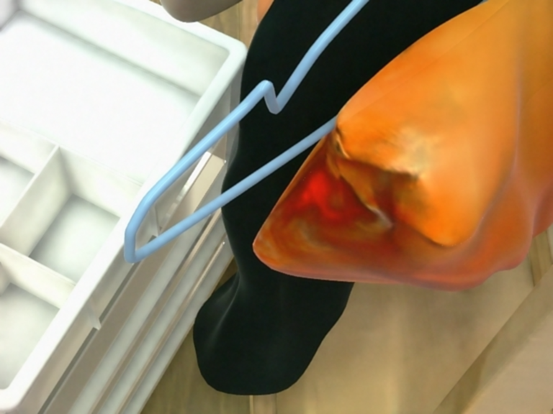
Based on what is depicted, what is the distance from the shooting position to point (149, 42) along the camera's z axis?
59.9 cm

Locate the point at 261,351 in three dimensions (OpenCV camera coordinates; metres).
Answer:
(-0.009, 0.085, 0.609)

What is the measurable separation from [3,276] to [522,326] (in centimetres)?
27.8

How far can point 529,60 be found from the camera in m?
0.494

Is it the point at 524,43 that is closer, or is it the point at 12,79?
the point at 524,43

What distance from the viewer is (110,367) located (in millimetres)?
612

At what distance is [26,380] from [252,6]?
44.6 cm

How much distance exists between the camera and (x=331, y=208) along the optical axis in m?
0.440

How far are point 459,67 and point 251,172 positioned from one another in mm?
102

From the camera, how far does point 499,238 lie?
496 millimetres

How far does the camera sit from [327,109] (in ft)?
1.513

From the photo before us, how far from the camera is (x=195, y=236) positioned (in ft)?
2.139

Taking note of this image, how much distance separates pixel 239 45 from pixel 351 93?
0.118 m

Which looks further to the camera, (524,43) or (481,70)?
(524,43)

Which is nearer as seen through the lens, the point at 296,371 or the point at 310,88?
the point at 310,88

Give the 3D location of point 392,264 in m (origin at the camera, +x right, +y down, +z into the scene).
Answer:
(0.054, 0.027, 0.479)

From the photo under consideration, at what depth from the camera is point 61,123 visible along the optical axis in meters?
0.610
